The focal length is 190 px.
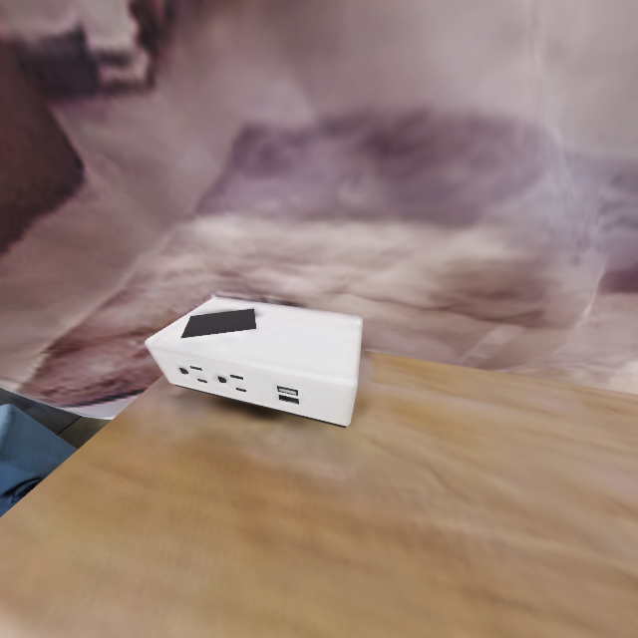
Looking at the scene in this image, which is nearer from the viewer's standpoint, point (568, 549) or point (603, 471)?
point (568, 549)

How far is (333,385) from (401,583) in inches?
3.09

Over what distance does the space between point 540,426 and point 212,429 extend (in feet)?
0.71

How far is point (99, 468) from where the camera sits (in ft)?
0.34

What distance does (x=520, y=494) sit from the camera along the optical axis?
96 mm

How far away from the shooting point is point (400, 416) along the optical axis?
0.423 ft

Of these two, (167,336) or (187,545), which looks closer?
(187,545)

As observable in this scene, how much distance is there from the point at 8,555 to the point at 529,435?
271 millimetres

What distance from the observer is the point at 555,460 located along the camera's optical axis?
0.11 meters

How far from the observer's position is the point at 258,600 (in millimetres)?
71

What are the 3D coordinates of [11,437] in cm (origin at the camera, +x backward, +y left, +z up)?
(-55.8, 92.0, -35.4)

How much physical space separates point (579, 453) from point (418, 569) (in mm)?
123

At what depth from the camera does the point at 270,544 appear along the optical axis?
0.08 metres

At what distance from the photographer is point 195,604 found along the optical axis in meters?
0.07

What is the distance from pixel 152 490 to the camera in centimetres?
9.6

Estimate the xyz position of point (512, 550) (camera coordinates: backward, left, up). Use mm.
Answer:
(-81, -84, -101)
